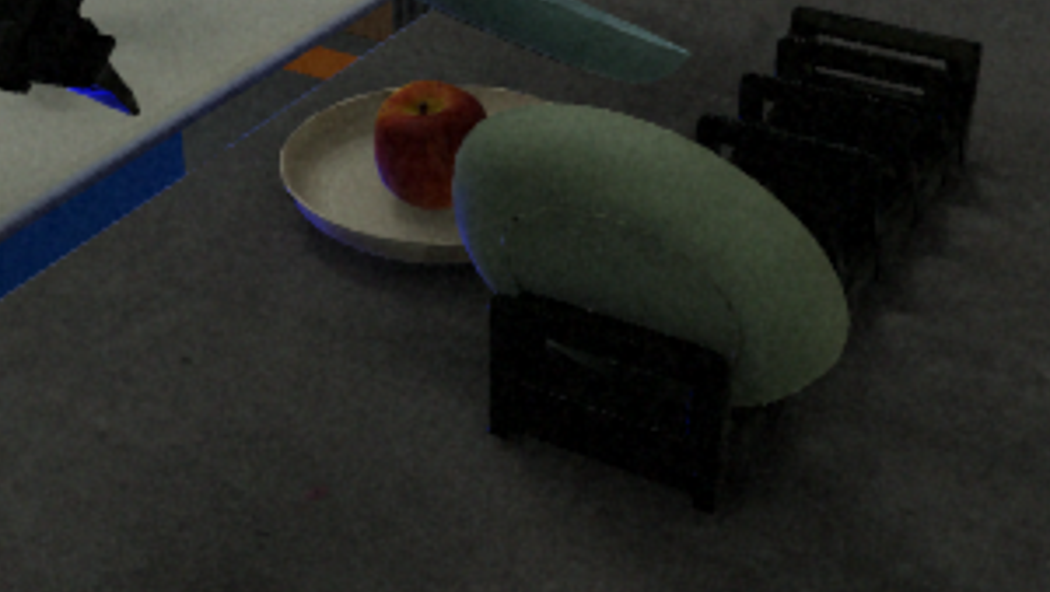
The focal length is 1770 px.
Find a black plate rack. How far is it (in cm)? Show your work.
Position in the image: (859, 141)
Edges: (776, 59), (930, 193)
Size in the image = sqrt((930 - 776)^2 + (193 - 59)^2) = 204 px
Real size: about 12.7 cm
Depth = focal length * real size / size in the image = 1770 * 12.7 / 204 = 110.2 cm
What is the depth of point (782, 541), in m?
0.791
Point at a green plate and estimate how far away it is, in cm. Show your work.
Position in the image: (729, 271)
Edges: (458, 153), (846, 336)
Size in the image = sqrt((846 - 458)^2 + (336 - 153)^2) = 429 px
Real size: about 18.7 cm
Depth = focal length * real size / size in the image = 1770 * 18.7 / 429 = 77.2 cm
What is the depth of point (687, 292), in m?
0.770
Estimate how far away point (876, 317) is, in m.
0.946
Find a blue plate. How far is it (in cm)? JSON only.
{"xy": [610, 36], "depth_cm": 84.9}
